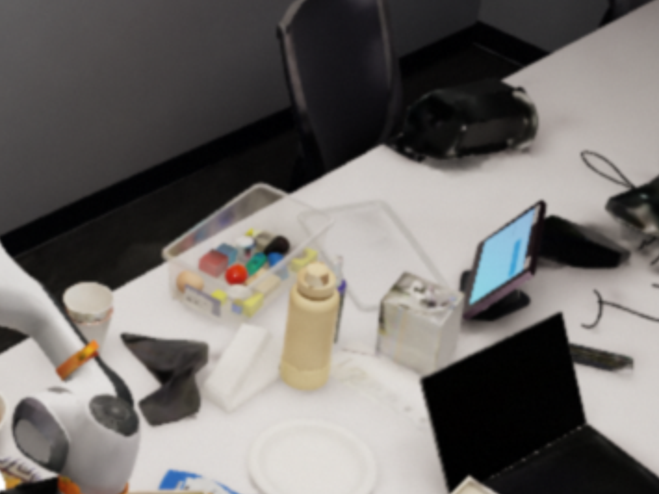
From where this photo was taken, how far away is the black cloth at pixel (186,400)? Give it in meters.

~2.30 meters

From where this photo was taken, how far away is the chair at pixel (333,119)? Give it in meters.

~3.21 meters

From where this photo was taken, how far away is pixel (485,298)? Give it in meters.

~2.53 meters

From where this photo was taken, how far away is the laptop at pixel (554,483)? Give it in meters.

~2.26 meters

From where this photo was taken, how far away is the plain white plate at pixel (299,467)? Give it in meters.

~2.24 meters

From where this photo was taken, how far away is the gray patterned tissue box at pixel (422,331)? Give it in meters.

~2.42 meters

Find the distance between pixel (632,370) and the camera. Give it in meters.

~2.53 meters

